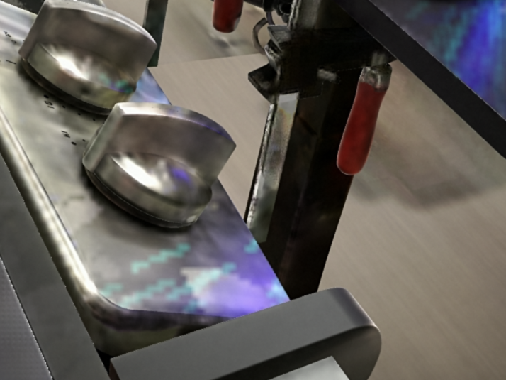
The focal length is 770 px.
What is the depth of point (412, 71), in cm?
41.7
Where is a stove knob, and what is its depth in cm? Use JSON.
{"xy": [104, 47], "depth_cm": 34.0}
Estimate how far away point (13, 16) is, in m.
0.372
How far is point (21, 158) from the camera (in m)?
0.269
